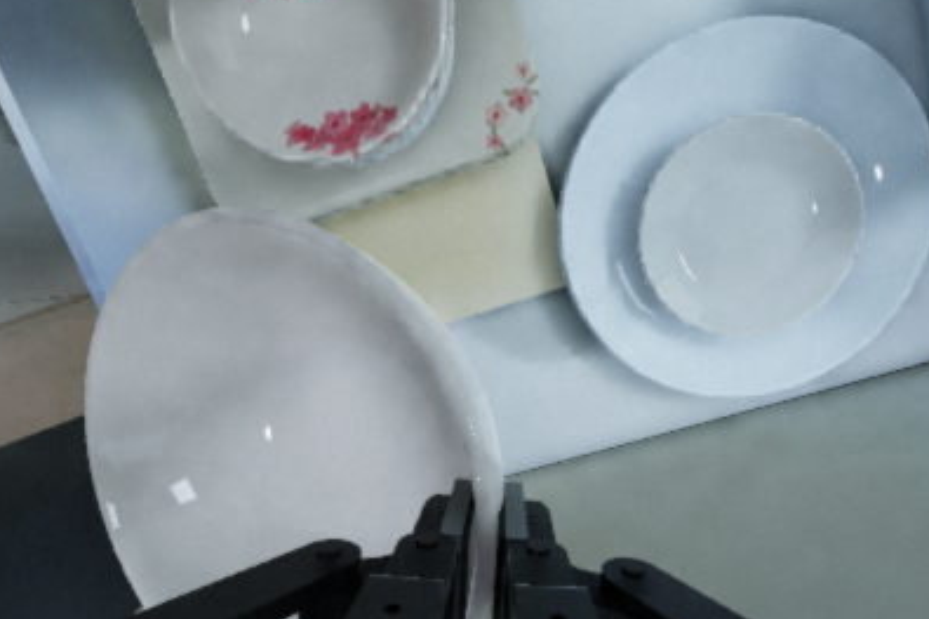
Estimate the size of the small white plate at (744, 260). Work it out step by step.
Physical size ≈ 15.1 cm
Edge pixels: (655, 176), (847, 272)
Size in pixels = √((847 − 655)² + (272 − 176)²) = 215 px
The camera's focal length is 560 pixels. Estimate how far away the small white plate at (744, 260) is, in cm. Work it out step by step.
Distance = focal length × physical size / size in pixels = 560 × 15.1 / 215 = 39.3 cm
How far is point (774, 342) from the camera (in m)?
0.434
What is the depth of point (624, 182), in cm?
41.8
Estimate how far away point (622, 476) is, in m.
0.425
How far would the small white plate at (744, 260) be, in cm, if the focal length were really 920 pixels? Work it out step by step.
Distance = focal length × physical size / size in pixels = 920 × 15.1 / 215 = 64.6 cm
